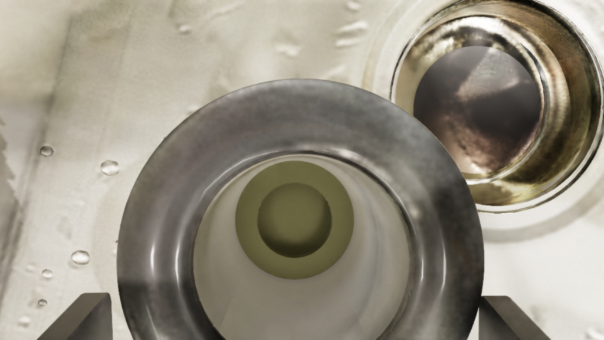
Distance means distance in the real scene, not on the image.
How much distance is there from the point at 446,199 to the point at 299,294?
0.10 metres

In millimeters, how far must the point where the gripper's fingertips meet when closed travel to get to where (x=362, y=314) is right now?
20

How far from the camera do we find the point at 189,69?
0.925ft

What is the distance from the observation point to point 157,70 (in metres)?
0.28

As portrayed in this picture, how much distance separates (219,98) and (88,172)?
141 mm

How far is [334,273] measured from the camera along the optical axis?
10.12 inches

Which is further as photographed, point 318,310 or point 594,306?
point 594,306

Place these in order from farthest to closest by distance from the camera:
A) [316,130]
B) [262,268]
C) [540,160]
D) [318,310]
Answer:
1. [540,160]
2. [262,268]
3. [318,310]
4. [316,130]

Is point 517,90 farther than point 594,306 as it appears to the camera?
Yes

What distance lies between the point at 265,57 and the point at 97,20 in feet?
0.23

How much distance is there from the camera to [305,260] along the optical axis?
0.27 m

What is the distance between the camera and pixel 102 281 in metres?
0.28

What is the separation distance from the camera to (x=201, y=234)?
0.17 metres

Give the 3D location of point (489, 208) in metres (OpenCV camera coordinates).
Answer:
(0.080, 0.016, 0.294)

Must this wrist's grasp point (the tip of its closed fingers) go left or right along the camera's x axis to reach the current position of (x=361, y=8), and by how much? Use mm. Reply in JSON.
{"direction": "right", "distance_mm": 26}

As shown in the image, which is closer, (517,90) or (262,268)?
(262,268)

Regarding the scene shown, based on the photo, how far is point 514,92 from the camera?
32.7cm

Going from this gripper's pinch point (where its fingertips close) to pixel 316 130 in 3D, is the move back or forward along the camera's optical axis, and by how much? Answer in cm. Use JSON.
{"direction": "back", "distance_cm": 2.1}

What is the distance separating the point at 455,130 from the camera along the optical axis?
1.072 feet

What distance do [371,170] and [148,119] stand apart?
14.9cm

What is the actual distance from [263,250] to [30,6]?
135mm

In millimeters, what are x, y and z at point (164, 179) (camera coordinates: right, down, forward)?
(-31, 2, 155)

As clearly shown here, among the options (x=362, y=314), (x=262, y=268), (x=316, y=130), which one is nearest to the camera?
(x=316, y=130)

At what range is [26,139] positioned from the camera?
10.94 inches

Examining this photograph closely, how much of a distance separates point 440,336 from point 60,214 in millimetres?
179

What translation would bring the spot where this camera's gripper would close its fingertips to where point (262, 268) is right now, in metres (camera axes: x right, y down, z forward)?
(-0.014, 0.001, 0.096)

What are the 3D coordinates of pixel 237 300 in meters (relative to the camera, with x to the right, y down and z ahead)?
(-0.019, 0.037, 0.199)
